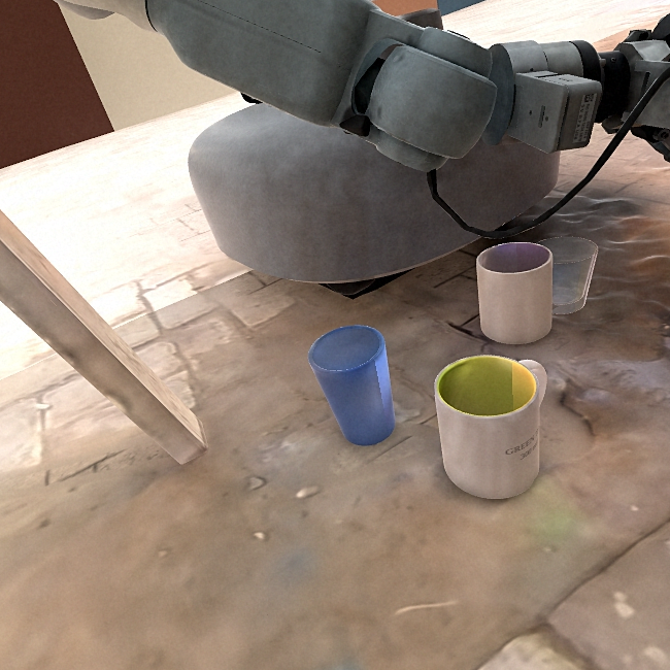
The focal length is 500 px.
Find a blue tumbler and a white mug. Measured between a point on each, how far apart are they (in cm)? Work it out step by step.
Blue tumbler: at (369, 401), depth ~ 48.2 cm
White mug: at (507, 282), depth ~ 55.7 cm
Gap across the image ~ 20.2 cm
Depth gap = 55.7 - 48.2 = 7.5 cm
Straight-line distance = sqrt(gap across the image**2 + depth gap**2) = sqrt(20.2**2 + 7.5**2) = 21.5 cm
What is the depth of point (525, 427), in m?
0.39
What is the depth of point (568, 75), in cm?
34.3
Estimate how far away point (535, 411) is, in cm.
39.6
